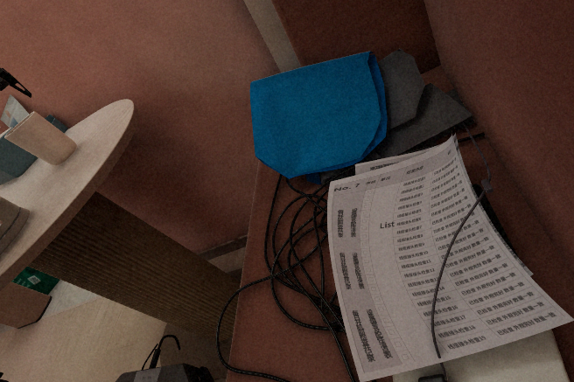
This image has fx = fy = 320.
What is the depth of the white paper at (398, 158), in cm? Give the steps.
Physical size ≈ 12.3 cm
Endpoints: (355, 169), (427, 151)
Apparent size = √((427 − 355)² + (169 − 151)²) = 74 px
Depth = focal length × physical size ÷ apparent size = 320 × 12.3 ÷ 74 = 53.2 cm
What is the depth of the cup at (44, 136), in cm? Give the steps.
Physical size ≈ 7.0 cm
Endpoints: (32, 153), (53, 125)
Apparent size = √((53 − 32)² + (153 − 125)²) = 35 px
Depth = focal length × physical size ÷ apparent size = 320 × 7.0 ÷ 35 = 64.0 cm
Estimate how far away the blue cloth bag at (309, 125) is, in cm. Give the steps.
Physical size ≈ 30.3 cm
Endpoints: (253, 139), (385, 107)
Apparent size = √((385 − 253)² + (139 − 107)²) = 136 px
Depth = focal length × physical size ÷ apparent size = 320 × 30.3 ÷ 136 = 71.3 cm
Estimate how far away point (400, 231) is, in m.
0.459
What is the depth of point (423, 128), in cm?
63.3
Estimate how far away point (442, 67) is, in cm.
75.1
